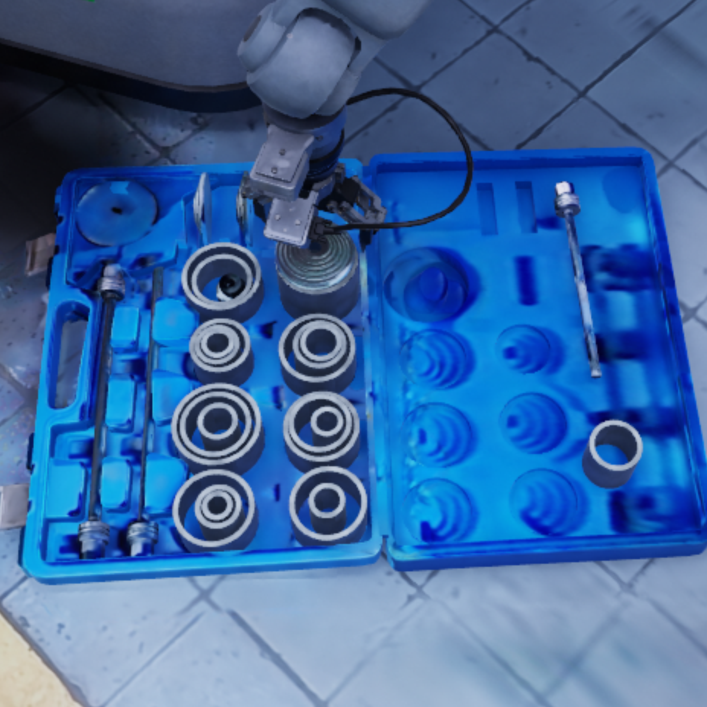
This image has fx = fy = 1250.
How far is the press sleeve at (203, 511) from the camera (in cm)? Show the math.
True size ≈ 8.0 cm
Edges: (172, 513), (255, 508)
Size in pixels = sqrt((255 - 172)^2 + (513 - 508)^2) = 83 px
Distance = focal length * true size / size in pixels = 1250 * 8.0 / 83 = 120.5 cm
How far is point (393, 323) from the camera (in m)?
1.39
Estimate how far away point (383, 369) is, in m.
1.34
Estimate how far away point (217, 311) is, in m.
1.34
